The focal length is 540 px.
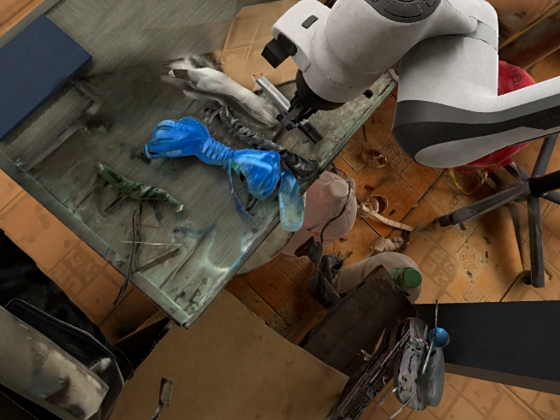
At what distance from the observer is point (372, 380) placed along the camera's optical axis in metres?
1.134

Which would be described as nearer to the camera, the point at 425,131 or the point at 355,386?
the point at 425,131

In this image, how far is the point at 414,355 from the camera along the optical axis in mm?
1154

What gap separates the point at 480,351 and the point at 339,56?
837 mm

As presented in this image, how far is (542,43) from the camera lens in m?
1.561

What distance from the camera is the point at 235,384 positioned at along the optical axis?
0.977 metres

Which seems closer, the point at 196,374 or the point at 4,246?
the point at 4,246

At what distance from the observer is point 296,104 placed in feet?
2.274

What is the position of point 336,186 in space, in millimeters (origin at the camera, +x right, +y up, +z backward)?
(120, 51, -1168)

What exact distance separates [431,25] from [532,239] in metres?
1.280

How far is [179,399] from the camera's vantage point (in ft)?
2.987

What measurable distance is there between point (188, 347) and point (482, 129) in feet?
1.972

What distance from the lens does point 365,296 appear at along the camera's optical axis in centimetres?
121.5

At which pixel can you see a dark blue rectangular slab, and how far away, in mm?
(27, 58), 745 mm

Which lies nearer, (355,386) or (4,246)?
(4,246)

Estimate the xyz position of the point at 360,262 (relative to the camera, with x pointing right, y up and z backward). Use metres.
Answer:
(0.206, -0.134, -1.434)

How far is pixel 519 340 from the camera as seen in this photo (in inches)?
41.85

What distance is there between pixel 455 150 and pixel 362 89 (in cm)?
13.7

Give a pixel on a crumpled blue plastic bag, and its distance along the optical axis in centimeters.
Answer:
(248, 162), 76.2 centimeters
